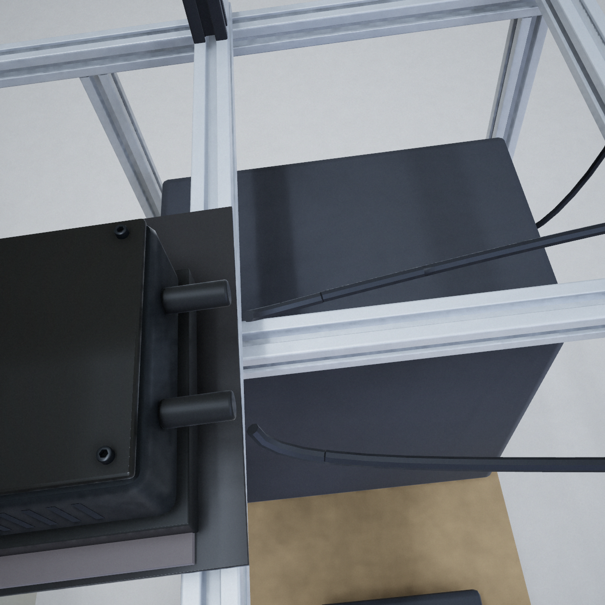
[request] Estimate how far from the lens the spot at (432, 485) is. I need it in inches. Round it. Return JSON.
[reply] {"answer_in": 24}
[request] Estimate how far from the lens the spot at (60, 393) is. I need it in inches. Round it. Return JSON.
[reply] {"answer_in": 7}
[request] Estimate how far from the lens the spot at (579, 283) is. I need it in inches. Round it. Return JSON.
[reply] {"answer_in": 11}
